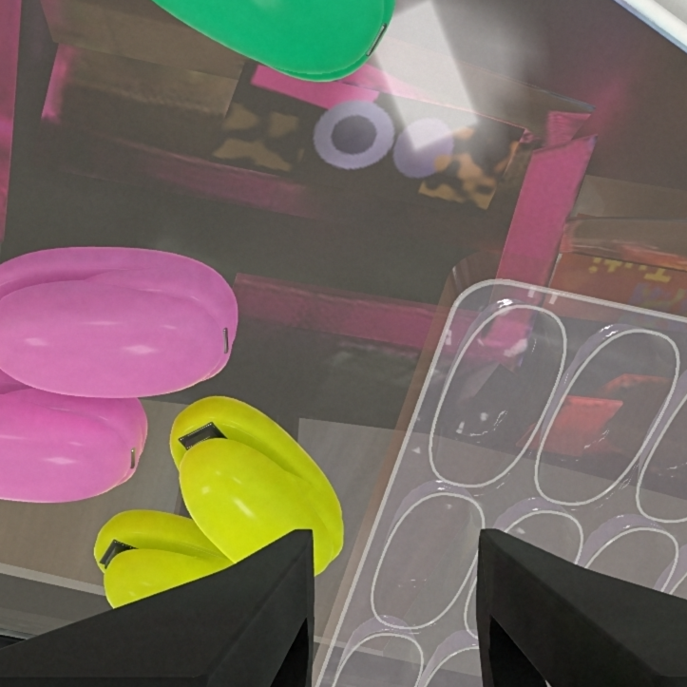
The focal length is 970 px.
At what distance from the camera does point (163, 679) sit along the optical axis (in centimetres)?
6.3

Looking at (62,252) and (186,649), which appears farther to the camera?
(62,252)

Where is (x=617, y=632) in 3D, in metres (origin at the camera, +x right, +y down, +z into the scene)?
(0.022, 0.023, 0.075)

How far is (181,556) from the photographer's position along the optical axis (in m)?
0.267

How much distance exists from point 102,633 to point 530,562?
51 mm

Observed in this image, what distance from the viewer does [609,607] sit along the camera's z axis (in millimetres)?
84

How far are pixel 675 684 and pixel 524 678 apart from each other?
63 millimetres

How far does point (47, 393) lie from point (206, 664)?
0.593 ft

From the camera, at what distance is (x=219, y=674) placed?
68 mm

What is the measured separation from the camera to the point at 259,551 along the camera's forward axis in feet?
0.380

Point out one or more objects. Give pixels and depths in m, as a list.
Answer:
- yellow oval block [250,503]: 0.237 m
- pink oval block [145,323]: 0.209 m

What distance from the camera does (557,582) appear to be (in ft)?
0.313

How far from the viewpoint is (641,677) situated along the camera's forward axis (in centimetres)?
6.6

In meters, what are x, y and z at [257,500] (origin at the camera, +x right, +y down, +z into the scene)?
(-0.021, 0.039, 0.238)

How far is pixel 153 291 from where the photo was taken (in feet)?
0.700

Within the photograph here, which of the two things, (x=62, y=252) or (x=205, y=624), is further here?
(x=62, y=252)

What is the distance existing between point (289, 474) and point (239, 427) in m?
0.019

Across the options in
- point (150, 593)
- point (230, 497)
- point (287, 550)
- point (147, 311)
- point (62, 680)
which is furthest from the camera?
point (150, 593)
